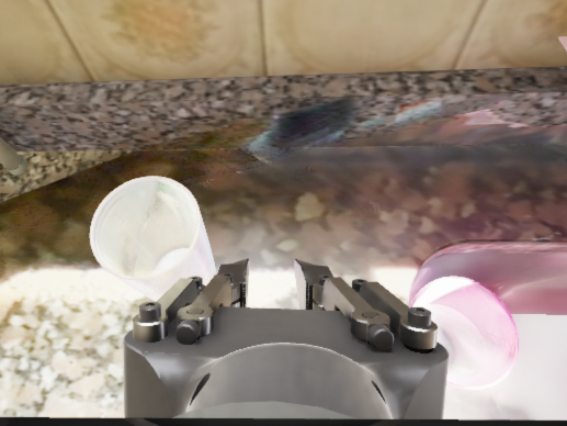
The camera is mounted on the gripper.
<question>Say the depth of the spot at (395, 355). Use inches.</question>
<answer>4.9 inches</answer>
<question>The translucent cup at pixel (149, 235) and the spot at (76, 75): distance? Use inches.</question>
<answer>6.2 inches</answer>
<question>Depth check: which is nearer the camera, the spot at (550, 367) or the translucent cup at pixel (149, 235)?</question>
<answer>the translucent cup at pixel (149, 235)</answer>
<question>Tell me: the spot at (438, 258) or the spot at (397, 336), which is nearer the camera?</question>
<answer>the spot at (397, 336)</answer>
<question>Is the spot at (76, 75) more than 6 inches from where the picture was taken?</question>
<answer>yes</answer>
